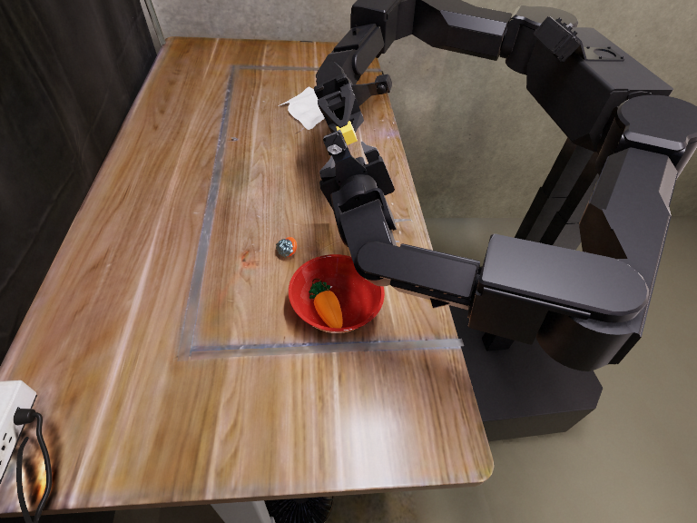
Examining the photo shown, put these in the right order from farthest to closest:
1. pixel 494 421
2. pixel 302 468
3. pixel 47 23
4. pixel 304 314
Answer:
pixel 494 421 → pixel 47 23 → pixel 304 314 → pixel 302 468

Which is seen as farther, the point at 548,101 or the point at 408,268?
the point at 548,101

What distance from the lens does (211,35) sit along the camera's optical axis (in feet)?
4.90

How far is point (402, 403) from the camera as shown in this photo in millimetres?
649

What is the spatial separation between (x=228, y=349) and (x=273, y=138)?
623 millimetres

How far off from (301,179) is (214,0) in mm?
870

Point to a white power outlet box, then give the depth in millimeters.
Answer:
(15, 391), 575 millimeters

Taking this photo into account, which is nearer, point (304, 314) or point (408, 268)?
point (408, 268)

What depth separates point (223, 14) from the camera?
56.99 inches

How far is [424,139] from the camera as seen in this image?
1.88 metres

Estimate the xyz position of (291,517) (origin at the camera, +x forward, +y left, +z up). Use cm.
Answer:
(121.0, 16.4, -73.7)

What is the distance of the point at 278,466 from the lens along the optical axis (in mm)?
578

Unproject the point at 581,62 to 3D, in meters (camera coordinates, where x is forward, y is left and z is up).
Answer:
(0.735, -0.408, 0.349)

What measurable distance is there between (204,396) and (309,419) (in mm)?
163

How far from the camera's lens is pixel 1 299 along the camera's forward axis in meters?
0.65

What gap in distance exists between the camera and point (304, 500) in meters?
1.25

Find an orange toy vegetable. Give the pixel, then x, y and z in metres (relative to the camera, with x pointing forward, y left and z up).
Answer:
(319, 294), at (0.722, 0.049, -0.057)

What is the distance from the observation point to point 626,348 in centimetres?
44.7

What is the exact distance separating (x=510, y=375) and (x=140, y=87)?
1.48m
